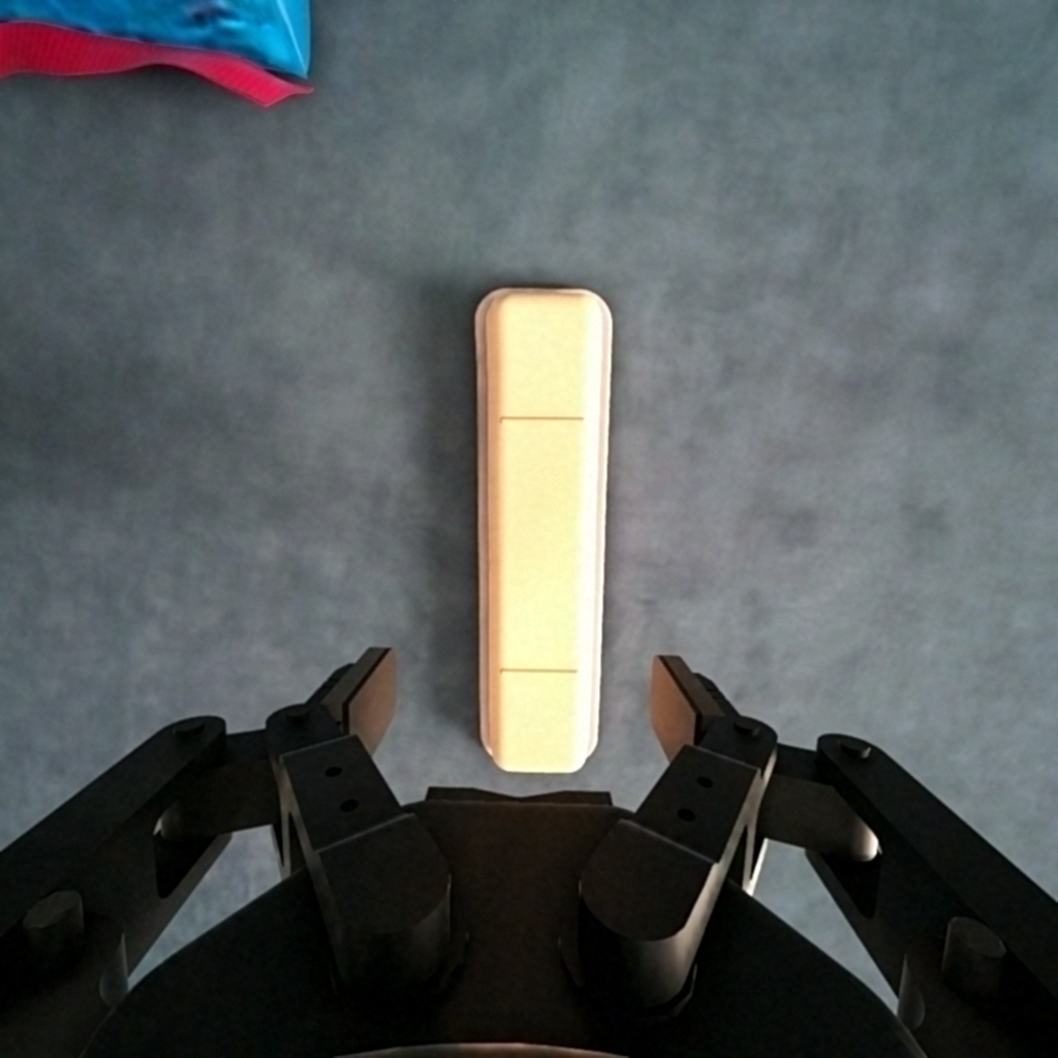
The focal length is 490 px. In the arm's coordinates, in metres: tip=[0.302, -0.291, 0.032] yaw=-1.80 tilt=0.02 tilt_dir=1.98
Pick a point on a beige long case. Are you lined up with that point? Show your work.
Beige long case: pixel (541, 684)
Going straight down, the gripper lands at: (527, 626)
Error right in the image: about 0.007 m
Error up in the image: about -0.024 m
Image right, in the arm's axes = (cos(yaw), sin(yaw)) = (cos(-1.80), sin(-1.80)) = (-0.227, -0.974)
Image up, in the arm's axes = (-sin(yaw), cos(yaw)) = (0.974, -0.227)
Move = error right * image right + error up * image up = 0.007 * (-0.227, -0.974) + (-0.024) * (0.974, -0.227) = (-0.025, -0.001) m
Goal = tip + move = (0.302, -0.291) + (-0.025, -0.001) = (0.277, -0.292) m
Length of the move = sqrt((-0.025)^2 + (-0.001)^2) = 0.025 m
Lined up (within 0.02 m)? 0.025 >= 0.02, so no
